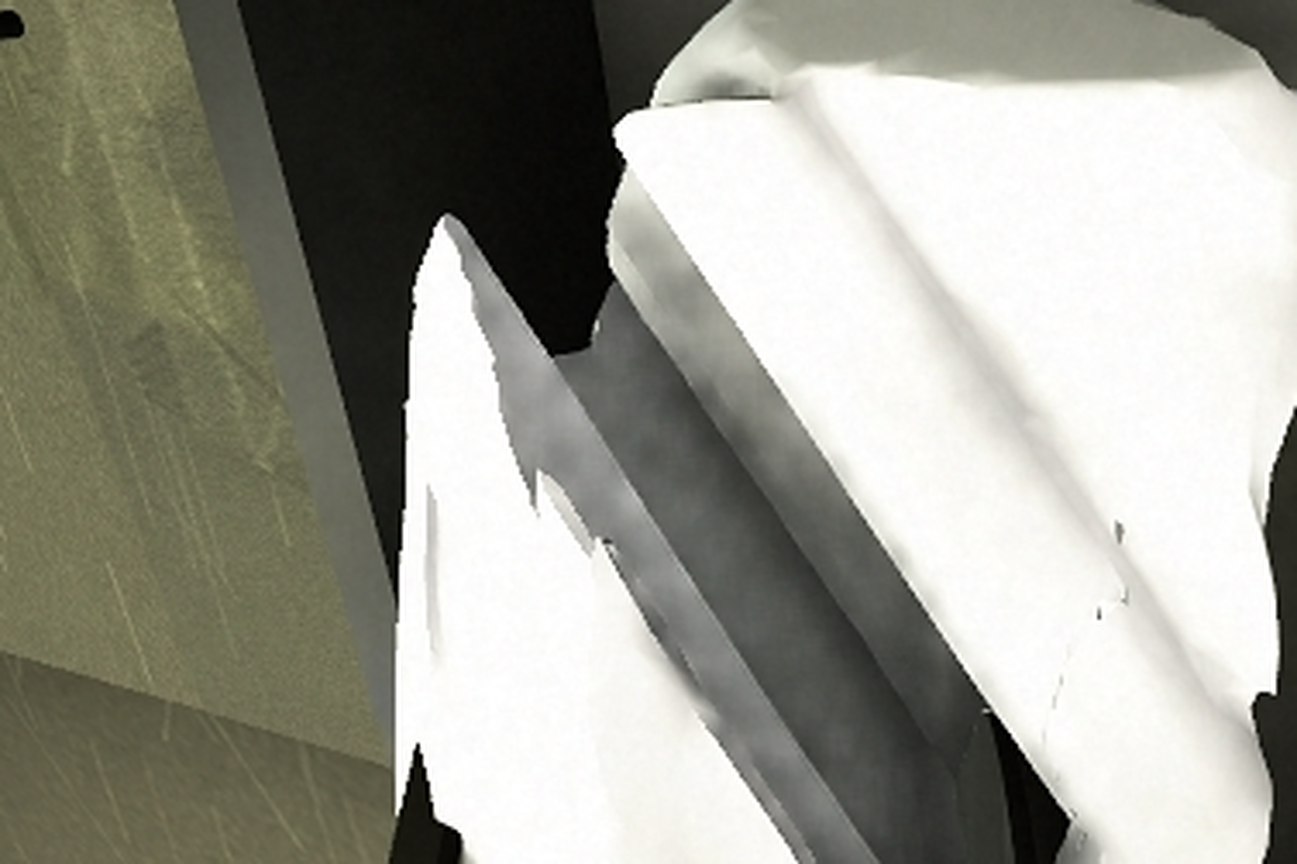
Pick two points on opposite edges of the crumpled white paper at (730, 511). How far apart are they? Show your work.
Actual size ~ 7.6 cm
Edge pixels: (406, 498), (1262, 534)
Size in pixels = sqrt((1262 - 406)**2 + (534 - 498)**2) = 857 px
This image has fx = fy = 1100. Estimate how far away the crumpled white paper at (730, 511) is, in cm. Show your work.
Distance from the camera = focal length * actual size / size in pixels = 1100 * 7.6 / 857 = 9.8 cm
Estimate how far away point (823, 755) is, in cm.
12.9
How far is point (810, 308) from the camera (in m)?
0.093
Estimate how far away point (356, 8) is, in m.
0.159
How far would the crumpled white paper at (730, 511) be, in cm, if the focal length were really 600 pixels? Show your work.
Distance from the camera = focal length * actual size / size in pixels = 600 * 7.6 / 857 = 5.3 cm
